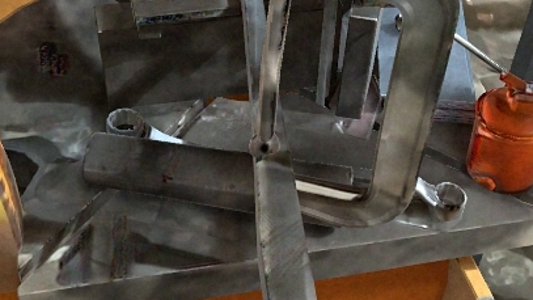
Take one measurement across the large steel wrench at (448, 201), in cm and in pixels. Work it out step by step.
True size: about 3.9 cm
Edge pixels: (421, 198), (464, 204)
Apparent size = sqrt((464 - 421)^2 + (204 - 198)^2) = 43 px
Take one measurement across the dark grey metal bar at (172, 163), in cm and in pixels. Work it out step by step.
True size: about 4.9 cm
Edge pixels: (167, 197), (176, 143)
Apparent size = sqrt((176 - 167)^2 + (197 - 143)^2) = 55 px
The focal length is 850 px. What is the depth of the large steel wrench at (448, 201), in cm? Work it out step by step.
Depth = focal length * true size / apparent size = 850 * 3.9 / 43 = 77.1 cm
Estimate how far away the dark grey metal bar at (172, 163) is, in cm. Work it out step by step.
Depth = focal length * true size / apparent size = 850 * 4.9 / 55 = 75.7 cm
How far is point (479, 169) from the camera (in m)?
0.79
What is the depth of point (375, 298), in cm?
89.9
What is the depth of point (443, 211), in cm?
75.8
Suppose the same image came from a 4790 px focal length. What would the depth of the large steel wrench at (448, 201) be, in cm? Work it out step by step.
Depth = focal length * true size / apparent size = 4790 * 3.9 / 43 = 434.4 cm
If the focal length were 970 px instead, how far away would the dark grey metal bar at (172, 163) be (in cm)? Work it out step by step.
Depth = focal length * true size / apparent size = 970 * 4.9 / 55 = 86.4 cm
